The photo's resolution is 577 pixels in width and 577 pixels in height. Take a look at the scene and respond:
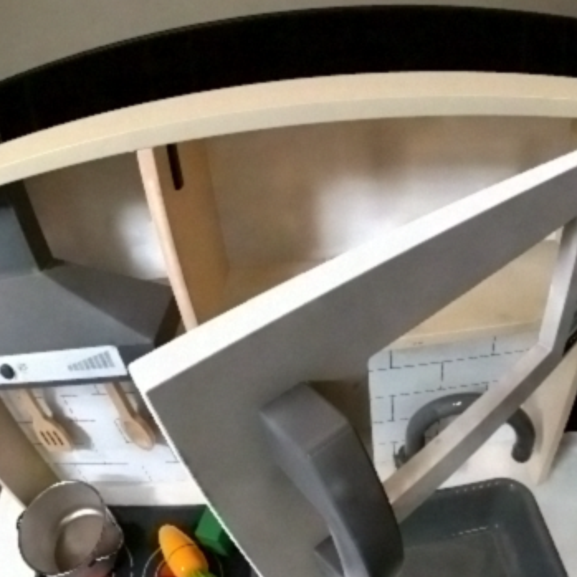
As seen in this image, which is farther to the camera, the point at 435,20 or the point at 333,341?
the point at 435,20

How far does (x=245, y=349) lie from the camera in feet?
0.264

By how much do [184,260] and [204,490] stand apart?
0.579 ft

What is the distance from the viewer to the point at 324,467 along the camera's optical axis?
0.258 ft

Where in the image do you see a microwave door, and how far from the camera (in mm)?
(250, 397), 86 mm

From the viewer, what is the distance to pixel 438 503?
0.427 metres

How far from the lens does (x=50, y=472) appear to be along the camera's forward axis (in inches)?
20.07

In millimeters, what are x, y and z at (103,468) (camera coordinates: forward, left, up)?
(504, 238, -212)

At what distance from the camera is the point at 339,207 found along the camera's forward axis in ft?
1.080

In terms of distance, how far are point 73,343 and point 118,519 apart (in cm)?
31.0

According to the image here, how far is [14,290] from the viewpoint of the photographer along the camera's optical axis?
0.286m

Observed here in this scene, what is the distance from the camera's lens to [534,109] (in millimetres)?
189

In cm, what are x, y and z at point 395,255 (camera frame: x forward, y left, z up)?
(9.4, -2.3, 0.7)

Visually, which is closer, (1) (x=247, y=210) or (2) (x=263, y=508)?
(2) (x=263, y=508)

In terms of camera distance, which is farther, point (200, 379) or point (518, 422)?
point (518, 422)

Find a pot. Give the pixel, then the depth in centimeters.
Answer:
[81, 553], 42.9 centimeters

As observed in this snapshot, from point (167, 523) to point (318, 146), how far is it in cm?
41.7

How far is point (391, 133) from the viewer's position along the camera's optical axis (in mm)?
297

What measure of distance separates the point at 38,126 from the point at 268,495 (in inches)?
45.95
